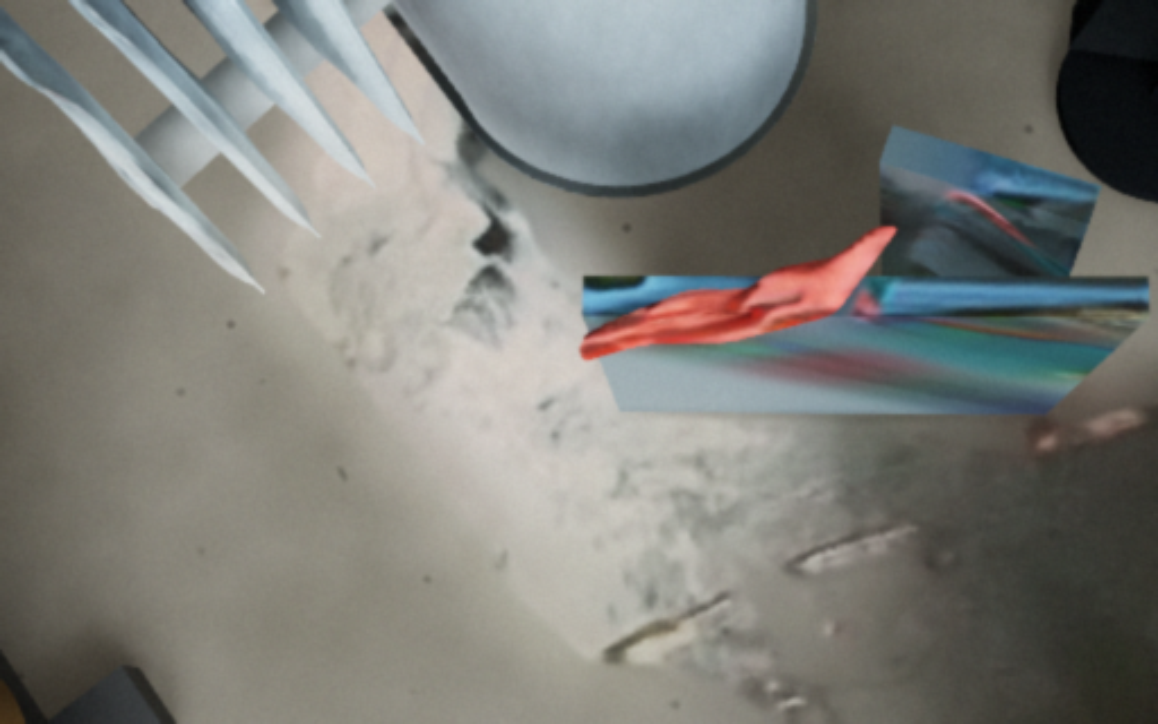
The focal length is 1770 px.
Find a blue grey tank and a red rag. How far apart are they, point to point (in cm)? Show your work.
Blue grey tank: at (591, 96), depth ≈ 128.9 cm
Red rag: at (745, 308), depth ≈ 120.2 cm
Offset across the image ≈ 18.8 cm
Depth offset = 128.9 - 120.2 = 8.7 cm
Total distance = √(offset across the image² + depth offset²) = √(18.8² + 8.7²) = 20.7 cm
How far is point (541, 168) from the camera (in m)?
1.503
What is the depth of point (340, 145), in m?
1.156
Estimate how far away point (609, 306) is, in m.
1.222
